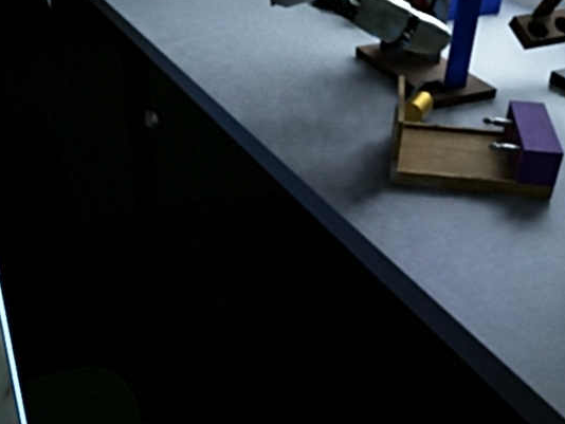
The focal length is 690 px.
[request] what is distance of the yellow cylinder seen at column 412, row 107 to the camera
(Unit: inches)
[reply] 29.5 inches
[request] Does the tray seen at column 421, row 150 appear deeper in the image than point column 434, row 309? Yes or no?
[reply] yes
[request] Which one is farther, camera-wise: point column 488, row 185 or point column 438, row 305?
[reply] point column 488, row 185
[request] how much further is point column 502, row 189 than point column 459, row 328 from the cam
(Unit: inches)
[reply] 5.4 inches
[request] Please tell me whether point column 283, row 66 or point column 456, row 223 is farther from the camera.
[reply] point column 283, row 66
